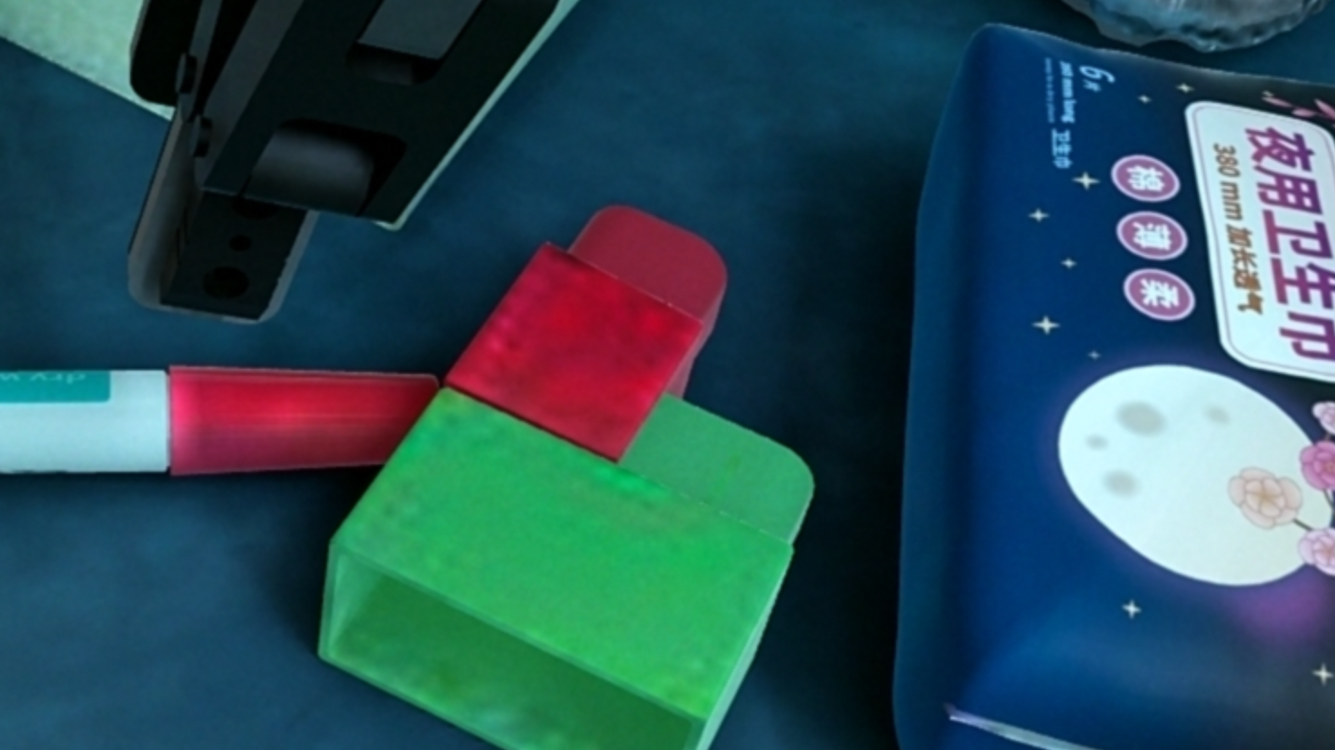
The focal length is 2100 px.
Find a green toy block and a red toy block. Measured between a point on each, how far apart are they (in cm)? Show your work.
Green toy block: pixel (602, 602), depth ~ 31.4 cm
Red toy block: pixel (537, 365), depth ~ 34.4 cm
Gap in the image plane ~ 3.8 cm
Depth gap = 34.4 - 31.4 = 3.0 cm
Total distance = sqrt(gap in the image plane**2 + depth gap**2) = sqrt(3.8**2 + 3.0**2) = 4.8 cm
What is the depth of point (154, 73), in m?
0.321
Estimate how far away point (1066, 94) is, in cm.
36.9
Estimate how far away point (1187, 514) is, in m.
0.309
